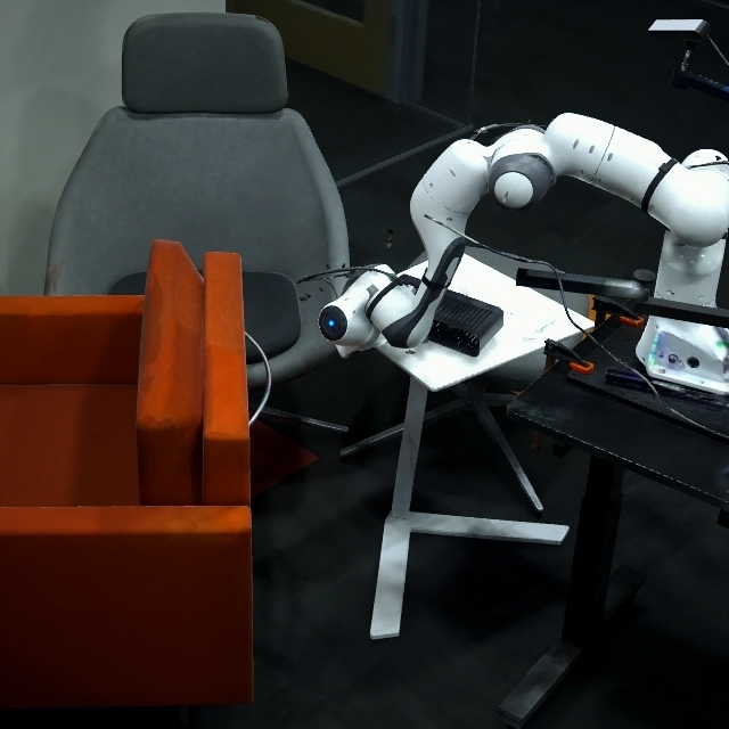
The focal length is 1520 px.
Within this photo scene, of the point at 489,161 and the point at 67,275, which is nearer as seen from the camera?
the point at 489,161

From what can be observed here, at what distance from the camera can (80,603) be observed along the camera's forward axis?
111.66 inches

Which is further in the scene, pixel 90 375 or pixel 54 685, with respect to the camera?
pixel 90 375

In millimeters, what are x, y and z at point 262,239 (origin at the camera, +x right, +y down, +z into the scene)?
(-267, -326, 3990)

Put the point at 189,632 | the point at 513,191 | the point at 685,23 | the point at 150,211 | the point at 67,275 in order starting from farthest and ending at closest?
the point at 150,211 → the point at 67,275 → the point at 685,23 → the point at 189,632 → the point at 513,191

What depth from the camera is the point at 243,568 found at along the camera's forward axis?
2817mm

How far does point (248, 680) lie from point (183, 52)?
64.92 inches

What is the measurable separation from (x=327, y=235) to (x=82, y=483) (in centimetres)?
101.1

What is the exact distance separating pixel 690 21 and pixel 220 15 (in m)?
1.247

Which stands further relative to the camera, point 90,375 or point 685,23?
point 90,375

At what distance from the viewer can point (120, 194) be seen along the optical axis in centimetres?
392.7

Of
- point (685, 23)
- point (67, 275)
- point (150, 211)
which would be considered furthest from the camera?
point (150, 211)

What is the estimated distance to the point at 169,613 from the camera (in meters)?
2.865

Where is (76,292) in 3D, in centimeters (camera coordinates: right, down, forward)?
(-70.4, -17.7, 372.9)

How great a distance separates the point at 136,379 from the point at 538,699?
1147 millimetres

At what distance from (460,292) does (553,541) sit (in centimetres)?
73.0

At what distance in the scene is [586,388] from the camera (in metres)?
2.867

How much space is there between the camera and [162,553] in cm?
278.1

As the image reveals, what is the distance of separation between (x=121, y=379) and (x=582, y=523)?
1.097 meters

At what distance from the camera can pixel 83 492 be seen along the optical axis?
10.295 feet

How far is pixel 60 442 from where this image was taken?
128.96 inches

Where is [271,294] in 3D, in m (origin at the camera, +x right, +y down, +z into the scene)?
(-0.234, -0.176, 3.838)

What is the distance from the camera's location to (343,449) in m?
3.977
